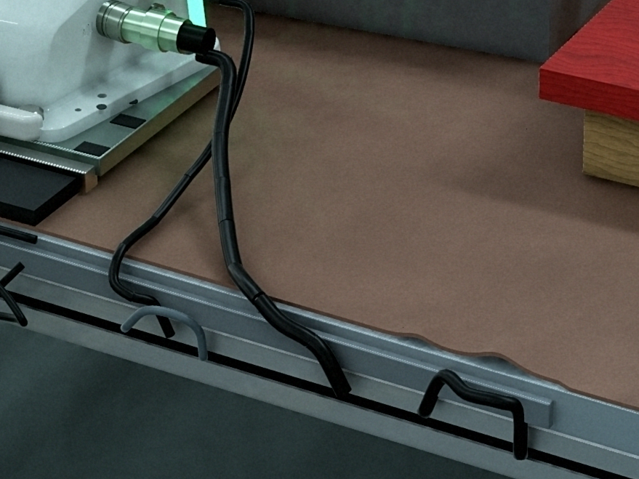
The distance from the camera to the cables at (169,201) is 217 cm.
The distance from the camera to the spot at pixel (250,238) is 215 cm.
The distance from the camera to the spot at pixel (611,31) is 221 cm.
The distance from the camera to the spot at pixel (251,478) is 333 cm.
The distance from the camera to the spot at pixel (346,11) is 238 cm.
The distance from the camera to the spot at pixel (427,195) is 219 cm.
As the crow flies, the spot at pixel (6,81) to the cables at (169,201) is 13 cm.
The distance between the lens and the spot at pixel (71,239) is 215 cm.
